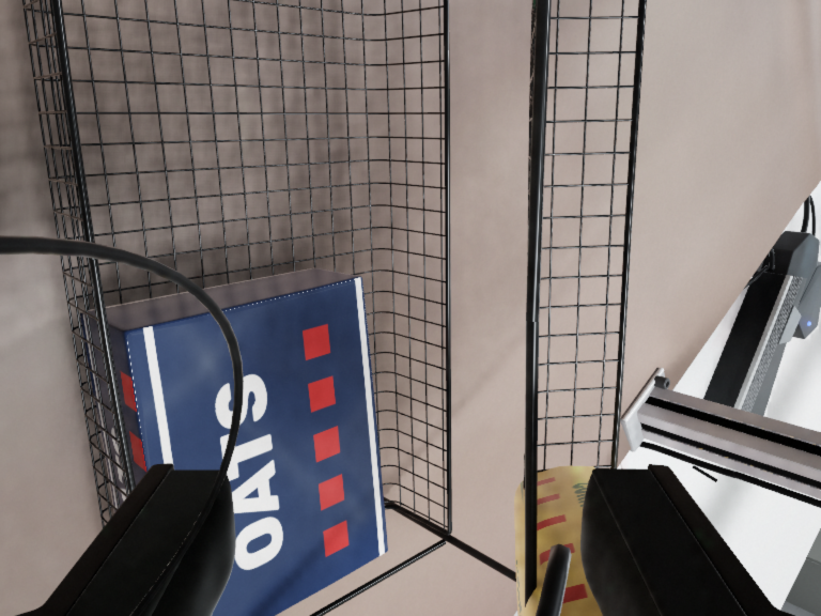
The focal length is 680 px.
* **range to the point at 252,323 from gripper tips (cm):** 17.2
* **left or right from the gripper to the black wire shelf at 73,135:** left
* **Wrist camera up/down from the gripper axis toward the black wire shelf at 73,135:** up
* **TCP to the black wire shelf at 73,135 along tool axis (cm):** 10.9
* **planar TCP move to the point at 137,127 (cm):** 12.3 to the left, 7.5 up
